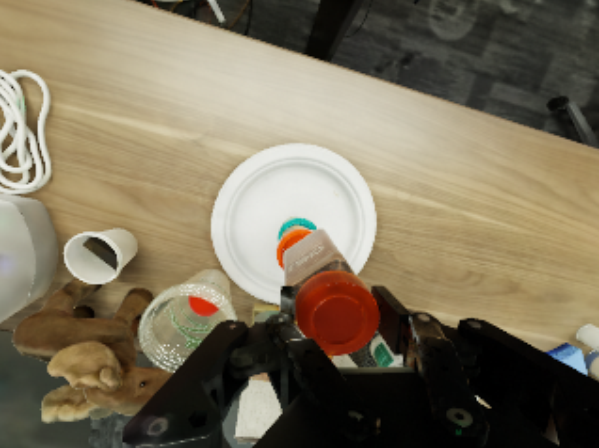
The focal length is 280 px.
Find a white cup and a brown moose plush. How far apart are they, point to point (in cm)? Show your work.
White cup: pixel (93, 270), depth: about 35.2 cm
Brown moose plush: pixel (106, 351), depth: about 27.4 cm
Gap in the image plane: about 9.8 cm
Depth gap = 35.2 - 27.4 = 7.8 cm
Total distance = sqrt(gap in the image plane^2 + depth gap^2) = sqrt(9.8^2 + 7.8^2) = 12.5 cm
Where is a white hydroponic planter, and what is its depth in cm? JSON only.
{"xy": [36, 256], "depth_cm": 34.5}
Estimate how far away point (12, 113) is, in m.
0.318
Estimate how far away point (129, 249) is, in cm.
36.0
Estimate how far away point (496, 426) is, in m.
0.074
